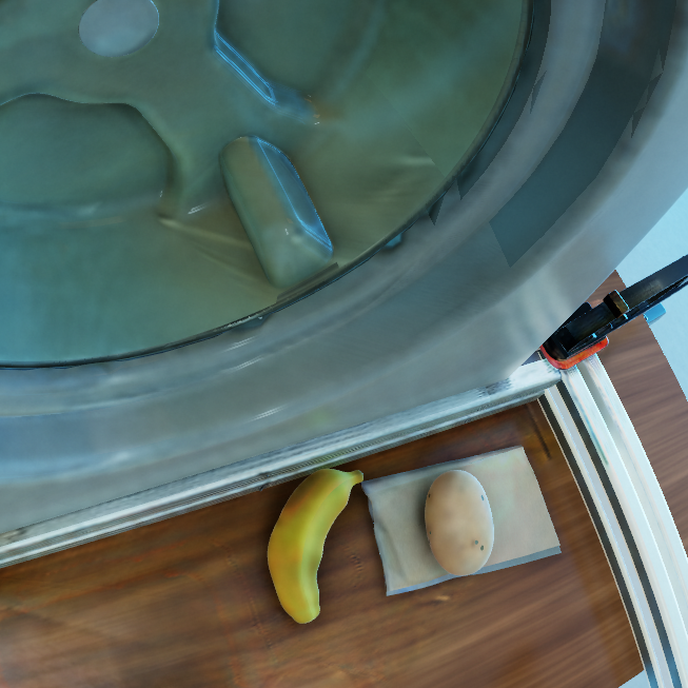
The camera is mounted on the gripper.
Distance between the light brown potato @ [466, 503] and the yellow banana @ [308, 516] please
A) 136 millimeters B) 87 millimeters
B
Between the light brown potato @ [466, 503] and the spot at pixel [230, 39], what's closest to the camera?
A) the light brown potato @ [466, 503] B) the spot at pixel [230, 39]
B
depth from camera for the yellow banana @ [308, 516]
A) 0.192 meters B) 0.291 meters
B
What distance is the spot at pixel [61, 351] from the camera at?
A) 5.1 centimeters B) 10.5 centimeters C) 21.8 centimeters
C
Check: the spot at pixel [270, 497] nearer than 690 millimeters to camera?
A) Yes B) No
A
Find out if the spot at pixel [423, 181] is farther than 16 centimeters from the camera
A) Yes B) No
A
